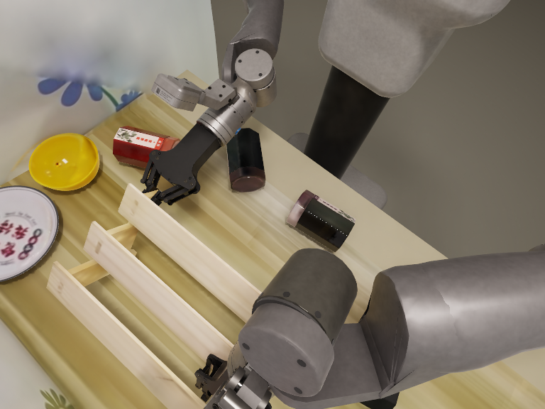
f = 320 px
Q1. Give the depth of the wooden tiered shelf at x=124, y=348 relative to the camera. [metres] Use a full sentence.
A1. From the viewpoint of this photo, the wooden tiered shelf at x=124, y=348 is 0.405 m away.

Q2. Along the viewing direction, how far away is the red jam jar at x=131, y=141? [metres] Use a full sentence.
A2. From where the picture was taken, the red jam jar at x=131, y=141 is about 0.606 m away.

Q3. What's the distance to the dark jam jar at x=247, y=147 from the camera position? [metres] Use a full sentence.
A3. Relative to the camera, the dark jam jar at x=247, y=147 sits at a depth of 0.624 m.

